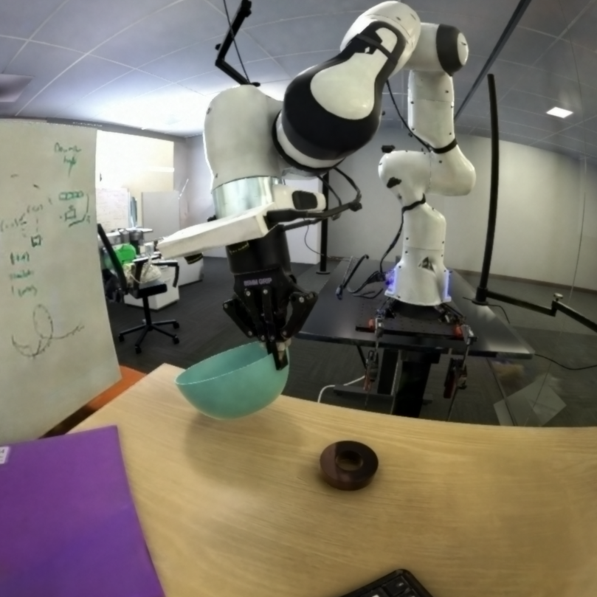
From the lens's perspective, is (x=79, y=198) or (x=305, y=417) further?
(x=79, y=198)

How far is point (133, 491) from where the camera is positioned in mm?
280

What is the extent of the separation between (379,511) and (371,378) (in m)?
0.369

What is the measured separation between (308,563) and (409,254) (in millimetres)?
677

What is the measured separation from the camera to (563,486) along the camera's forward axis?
0.790 feet

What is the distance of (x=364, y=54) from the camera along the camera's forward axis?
0.247 m

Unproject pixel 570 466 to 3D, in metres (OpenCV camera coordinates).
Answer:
(0.413, 0.254, 0.268)

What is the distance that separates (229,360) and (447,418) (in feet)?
1.749

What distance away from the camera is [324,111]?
231mm

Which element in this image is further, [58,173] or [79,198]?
[79,198]

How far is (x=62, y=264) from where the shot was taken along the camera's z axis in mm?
485

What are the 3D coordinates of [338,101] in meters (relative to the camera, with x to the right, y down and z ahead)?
(0.036, -0.177, 0.228)

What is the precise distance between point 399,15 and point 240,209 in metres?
0.419

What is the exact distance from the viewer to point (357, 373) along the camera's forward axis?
1.971 m

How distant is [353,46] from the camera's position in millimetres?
247

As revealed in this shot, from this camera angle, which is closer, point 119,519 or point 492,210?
point 119,519

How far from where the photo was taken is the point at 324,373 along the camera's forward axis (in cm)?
198.3
